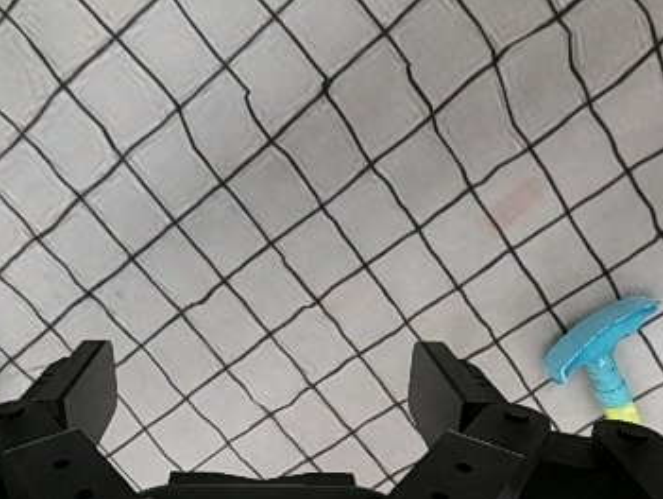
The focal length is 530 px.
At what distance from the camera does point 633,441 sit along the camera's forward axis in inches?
3.90

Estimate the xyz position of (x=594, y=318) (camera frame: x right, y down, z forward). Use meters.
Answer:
(0.159, 0.046, 0.352)

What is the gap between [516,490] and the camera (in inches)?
3.34

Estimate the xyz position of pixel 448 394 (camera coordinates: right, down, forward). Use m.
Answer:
(0.026, 0.033, 0.120)

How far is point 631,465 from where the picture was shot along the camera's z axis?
0.301ft

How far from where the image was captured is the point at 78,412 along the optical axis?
108 mm

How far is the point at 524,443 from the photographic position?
96 mm

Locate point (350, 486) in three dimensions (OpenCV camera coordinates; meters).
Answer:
(0.003, 0.038, 0.082)

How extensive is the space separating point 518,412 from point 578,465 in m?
0.013

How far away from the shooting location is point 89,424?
0.379 ft

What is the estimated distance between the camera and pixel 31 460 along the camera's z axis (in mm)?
71

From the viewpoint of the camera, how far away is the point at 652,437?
10.1 cm

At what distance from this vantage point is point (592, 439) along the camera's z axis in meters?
0.102
